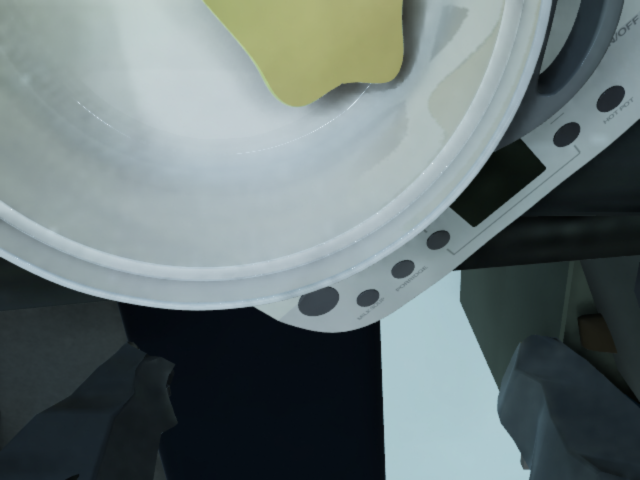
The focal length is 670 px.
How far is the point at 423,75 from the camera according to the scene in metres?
0.155

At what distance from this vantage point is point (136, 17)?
15.7 centimetres

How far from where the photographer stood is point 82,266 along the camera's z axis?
13.1cm

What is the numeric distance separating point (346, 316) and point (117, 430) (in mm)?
144

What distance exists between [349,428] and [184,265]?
0.356 meters

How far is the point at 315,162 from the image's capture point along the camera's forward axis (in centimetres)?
17.0

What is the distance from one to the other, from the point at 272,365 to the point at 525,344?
1.161 feet

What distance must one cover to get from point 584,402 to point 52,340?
0.502 metres

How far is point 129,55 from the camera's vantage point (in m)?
0.161

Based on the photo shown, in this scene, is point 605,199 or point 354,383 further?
point 354,383

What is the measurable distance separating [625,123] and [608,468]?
0.493 feet

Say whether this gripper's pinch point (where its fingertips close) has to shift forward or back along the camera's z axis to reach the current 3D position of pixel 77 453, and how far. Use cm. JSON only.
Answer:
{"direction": "back", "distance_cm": 2.8}

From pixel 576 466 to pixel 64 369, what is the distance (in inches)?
20.46

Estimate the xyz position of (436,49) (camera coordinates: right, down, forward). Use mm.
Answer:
(26, -43, 152)

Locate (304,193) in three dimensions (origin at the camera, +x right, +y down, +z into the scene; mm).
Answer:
(-4, -11, 159)

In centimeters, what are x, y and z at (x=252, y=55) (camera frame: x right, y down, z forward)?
(-1.4, -3.9, 14.2)

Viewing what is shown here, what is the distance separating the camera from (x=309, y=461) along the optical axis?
0.479 metres

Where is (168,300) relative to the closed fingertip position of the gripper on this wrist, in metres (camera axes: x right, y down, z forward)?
(-0.032, -0.008, 0.031)

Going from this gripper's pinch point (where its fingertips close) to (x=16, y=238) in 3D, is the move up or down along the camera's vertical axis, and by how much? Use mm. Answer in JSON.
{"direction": "up", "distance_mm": 20}

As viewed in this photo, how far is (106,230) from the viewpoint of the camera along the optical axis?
0.459 feet

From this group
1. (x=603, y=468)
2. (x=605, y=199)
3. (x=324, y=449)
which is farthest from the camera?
(x=324, y=449)

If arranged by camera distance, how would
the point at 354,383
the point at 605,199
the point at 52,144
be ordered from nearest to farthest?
the point at 52,144
the point at 605,199
the point at 354,383

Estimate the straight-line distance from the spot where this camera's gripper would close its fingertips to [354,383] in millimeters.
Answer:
355

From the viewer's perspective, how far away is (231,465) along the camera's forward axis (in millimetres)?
475

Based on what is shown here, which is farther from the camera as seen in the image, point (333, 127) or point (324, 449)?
point (324, 449)

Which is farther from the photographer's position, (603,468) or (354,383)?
(354,383)

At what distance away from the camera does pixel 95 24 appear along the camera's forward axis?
0.157 m
